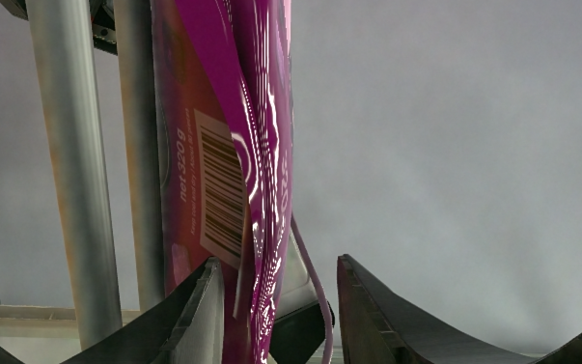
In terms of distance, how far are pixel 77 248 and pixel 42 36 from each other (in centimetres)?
4.4

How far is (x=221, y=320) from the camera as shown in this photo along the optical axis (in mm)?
141

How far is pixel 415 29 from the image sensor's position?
0.665 metres

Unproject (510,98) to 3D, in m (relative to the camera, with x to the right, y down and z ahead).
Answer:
(0.292, -0.111, 0.705)

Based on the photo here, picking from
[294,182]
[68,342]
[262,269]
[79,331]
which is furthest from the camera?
[294,182]

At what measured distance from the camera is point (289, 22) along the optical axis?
0.186 m

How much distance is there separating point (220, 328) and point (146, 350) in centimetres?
5.6

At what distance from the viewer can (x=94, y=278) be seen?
0.374ft

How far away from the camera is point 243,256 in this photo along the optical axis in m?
0.149

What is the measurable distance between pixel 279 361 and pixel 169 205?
312 mm

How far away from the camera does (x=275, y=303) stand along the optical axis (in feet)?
0.578

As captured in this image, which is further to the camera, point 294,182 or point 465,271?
point 465,271

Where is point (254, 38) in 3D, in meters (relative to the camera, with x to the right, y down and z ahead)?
(-0.008, -0.031, 0.114)

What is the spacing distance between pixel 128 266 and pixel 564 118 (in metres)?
0.659

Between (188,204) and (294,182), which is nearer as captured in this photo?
(188,204)

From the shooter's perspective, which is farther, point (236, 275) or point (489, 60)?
point (489, 60)

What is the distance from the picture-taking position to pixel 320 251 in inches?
31.51

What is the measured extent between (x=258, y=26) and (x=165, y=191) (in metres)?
0.081

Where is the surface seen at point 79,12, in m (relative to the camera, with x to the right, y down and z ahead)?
(-0.035, -0.029, 0.089)

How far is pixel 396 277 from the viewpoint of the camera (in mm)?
823

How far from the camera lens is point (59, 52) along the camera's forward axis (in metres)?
0.090

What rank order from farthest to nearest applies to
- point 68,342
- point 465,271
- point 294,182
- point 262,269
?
point 465,271
point 294,182
point 68,342
point 262,269

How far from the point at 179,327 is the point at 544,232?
0.807m
